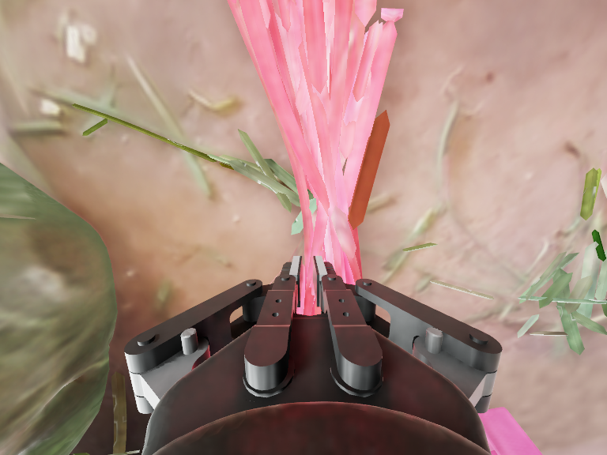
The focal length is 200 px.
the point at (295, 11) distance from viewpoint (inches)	5.2
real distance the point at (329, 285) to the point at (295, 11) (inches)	7.0
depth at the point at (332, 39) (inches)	5.4
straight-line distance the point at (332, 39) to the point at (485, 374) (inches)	7.8
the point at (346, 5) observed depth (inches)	5.2
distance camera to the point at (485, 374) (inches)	2.5
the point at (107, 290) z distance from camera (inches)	7.8
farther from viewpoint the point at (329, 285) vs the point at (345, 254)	point at (345, 254)
